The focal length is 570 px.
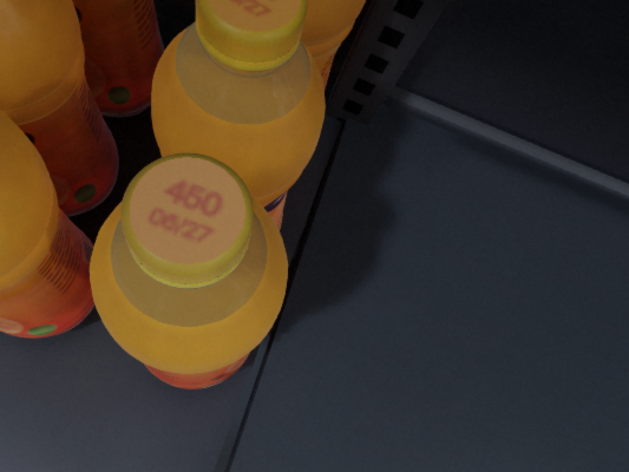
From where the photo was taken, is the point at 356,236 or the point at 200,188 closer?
the point at 200,188

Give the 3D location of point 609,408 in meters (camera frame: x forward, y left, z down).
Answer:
(0.365, -0.190, 0.111)

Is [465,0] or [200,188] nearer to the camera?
[200,188]

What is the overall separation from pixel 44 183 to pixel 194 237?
0.090 m

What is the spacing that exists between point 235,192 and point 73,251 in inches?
5.84

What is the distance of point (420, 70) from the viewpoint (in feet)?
1.144

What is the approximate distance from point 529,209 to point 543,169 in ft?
0.112

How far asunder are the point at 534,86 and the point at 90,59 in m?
0.248

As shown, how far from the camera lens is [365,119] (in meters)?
0.380

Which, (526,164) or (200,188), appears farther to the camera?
(526,164)

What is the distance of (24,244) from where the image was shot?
18.9 cm

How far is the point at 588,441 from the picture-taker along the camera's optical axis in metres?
0.356

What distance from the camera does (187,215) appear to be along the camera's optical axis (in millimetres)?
134

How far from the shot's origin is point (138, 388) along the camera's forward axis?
1.031ft

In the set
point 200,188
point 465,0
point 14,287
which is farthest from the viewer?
point 465,0

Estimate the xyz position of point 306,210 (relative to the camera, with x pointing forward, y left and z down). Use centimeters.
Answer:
(36.6, 0.5, -1.6)

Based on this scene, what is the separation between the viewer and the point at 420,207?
377 mm

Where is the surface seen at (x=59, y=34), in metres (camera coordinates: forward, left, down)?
(0.203, 0.091, -0.072)

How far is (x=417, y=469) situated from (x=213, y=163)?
260 mm

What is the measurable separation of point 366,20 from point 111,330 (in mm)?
208

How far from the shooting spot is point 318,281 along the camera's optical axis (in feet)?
1.147

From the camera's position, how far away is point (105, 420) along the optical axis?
306mm

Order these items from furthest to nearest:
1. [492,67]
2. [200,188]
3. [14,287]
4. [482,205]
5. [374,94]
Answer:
[482,205] > [374,94] > [492,67] > [14,287] > [200,188]
